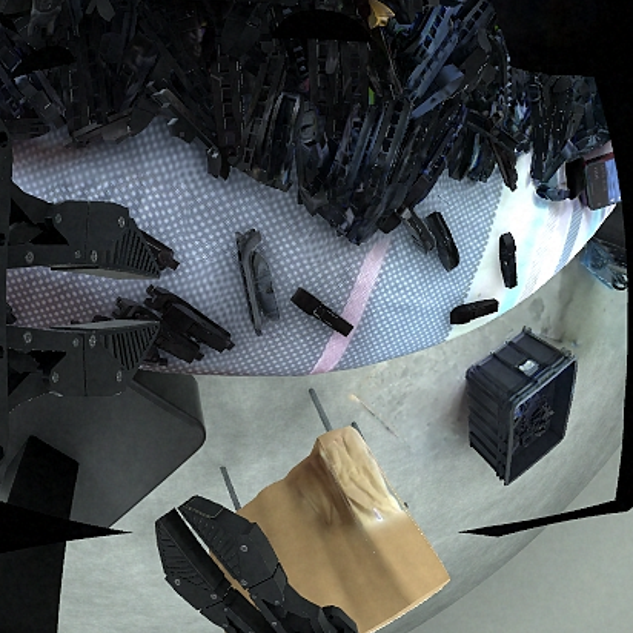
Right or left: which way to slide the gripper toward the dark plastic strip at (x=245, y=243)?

Relative to my fingers, the dark plastic strip at (x=245, y=243) is on my right.

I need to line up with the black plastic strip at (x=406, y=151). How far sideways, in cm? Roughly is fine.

The side-to-side move that centers the gripper on the black plastic strip at (x=406, y=151) is 16 cm right.

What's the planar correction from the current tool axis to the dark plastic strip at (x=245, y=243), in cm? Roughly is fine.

The sideways and vertical offset from the gripper's axis to the dark plastic strip at (x=245, y=243) is 5 cm right and 4 cm up.

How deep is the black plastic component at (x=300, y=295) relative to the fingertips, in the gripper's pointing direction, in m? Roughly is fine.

Along the tool axis, the black plastic component at (x=300, y=295) sits beyond the tool tip by 0.09 m.

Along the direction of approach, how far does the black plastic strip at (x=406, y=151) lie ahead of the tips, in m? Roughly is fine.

The gripper's remaining advance to be level with the black plastic strip at (x=406, y=151) is 0.05 m.

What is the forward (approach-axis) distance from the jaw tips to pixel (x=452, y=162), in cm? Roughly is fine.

To be level with pixel (x=452, y=162), the gripper must still advance 8 cm.

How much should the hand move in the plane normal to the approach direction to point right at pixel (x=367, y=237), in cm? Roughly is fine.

In gripper coordinates, pointing the fingers straight at pixel (x=367, y=237) calls for a shift of 14 cm right and 5 cm up.

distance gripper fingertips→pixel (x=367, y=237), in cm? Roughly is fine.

Right now, pixel (x=367, y=237) is 17 cm from the gripper tips.

